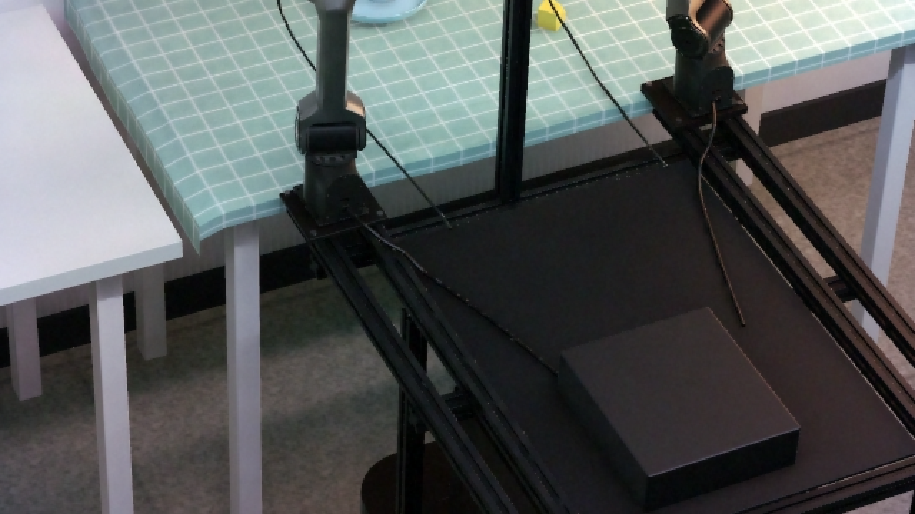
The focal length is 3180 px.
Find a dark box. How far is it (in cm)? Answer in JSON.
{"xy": [709, 421], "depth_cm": 420.3}
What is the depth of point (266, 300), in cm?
552.6
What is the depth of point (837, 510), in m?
4.221
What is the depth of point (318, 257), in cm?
452.6
